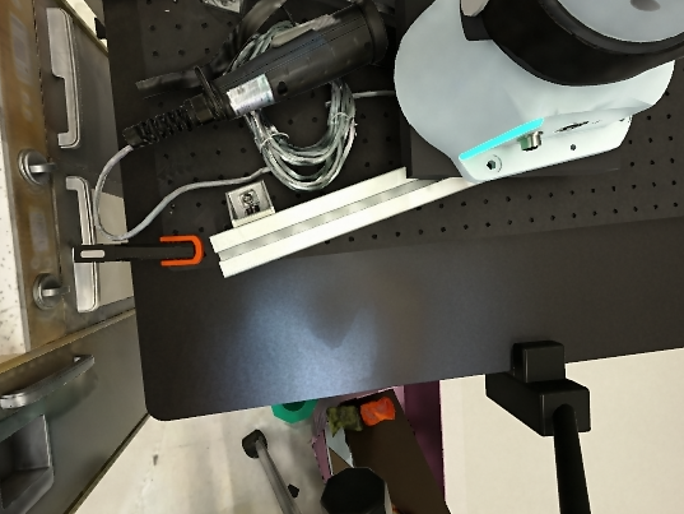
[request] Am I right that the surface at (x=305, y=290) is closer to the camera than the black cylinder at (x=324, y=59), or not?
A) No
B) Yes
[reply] A
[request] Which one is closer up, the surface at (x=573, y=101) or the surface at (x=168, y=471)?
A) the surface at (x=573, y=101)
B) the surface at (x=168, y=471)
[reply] A
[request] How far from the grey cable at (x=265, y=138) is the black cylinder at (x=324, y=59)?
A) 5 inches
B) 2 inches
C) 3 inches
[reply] C
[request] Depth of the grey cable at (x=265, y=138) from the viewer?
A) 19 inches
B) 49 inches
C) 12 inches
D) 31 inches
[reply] C
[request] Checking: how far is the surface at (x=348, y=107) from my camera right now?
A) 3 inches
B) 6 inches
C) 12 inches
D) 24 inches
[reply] C
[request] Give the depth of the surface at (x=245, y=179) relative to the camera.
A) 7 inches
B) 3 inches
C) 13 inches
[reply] C
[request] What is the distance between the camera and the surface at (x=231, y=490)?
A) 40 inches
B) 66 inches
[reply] A
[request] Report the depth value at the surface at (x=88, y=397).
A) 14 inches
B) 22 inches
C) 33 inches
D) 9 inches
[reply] B
